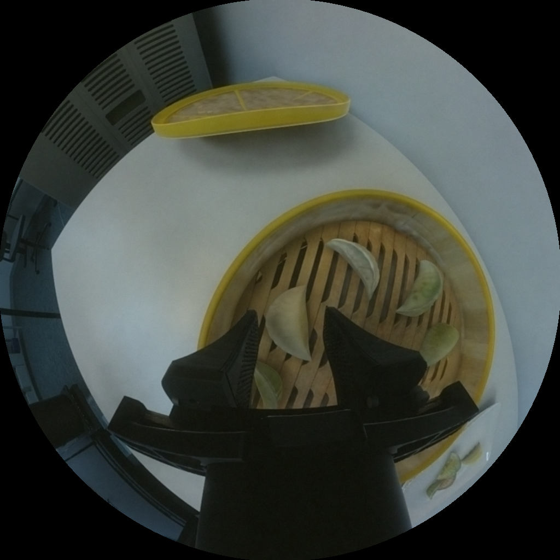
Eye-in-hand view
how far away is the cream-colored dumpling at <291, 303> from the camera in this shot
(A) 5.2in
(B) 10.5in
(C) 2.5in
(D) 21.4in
A
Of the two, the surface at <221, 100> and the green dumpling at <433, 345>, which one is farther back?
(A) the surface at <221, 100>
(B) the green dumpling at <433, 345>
A
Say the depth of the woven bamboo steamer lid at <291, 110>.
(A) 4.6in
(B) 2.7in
A
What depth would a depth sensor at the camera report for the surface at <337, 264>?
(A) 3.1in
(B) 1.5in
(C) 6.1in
C
